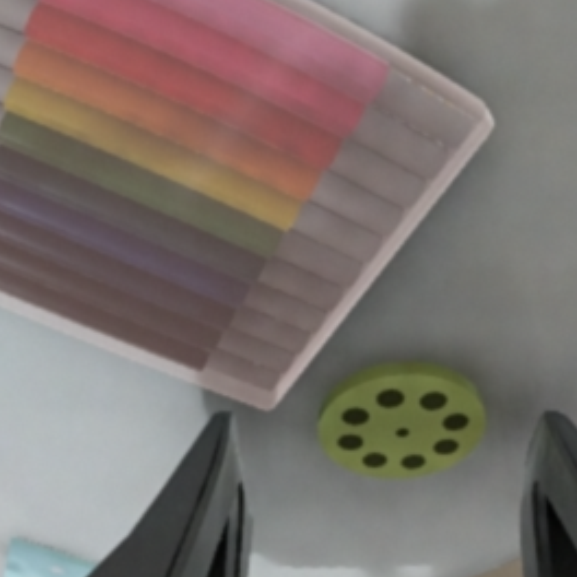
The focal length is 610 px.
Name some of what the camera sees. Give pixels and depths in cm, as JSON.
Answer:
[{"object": "green stencil disc", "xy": [429, 429], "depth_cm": 10.5}]

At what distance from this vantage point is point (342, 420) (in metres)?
0.104

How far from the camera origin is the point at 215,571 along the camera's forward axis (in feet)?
0.301

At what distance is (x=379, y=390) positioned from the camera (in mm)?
99

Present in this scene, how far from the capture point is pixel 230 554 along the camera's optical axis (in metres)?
0.096

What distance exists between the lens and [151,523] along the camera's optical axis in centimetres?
7.3

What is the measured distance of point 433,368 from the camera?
0.098 meters

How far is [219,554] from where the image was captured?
93 millimetres

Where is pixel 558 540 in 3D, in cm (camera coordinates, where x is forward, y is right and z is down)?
(8.9, 4.5, 4.2)

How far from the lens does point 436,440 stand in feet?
0.350

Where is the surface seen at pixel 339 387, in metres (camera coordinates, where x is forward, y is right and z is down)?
(0.101, 0.009, 0.017)
